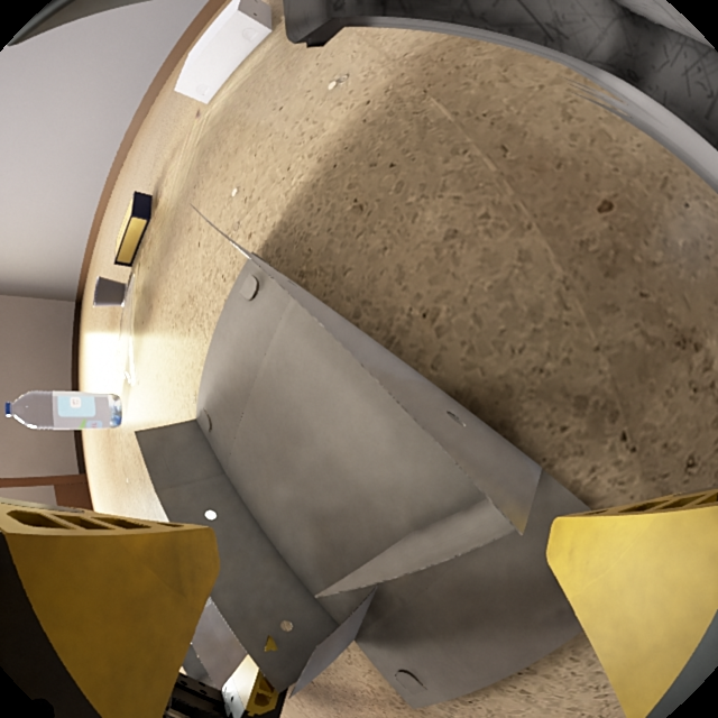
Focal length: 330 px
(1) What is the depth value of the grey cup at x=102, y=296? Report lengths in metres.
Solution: 0.601 metres
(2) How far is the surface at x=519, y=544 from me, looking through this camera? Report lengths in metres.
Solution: 0.125 metres
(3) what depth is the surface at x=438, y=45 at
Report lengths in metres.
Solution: 0.161 metres
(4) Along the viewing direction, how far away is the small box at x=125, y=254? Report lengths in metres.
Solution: 0.611 metres
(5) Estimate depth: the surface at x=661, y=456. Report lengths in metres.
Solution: 0.093 metres
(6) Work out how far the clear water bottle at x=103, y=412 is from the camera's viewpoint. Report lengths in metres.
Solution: 0.596 metres
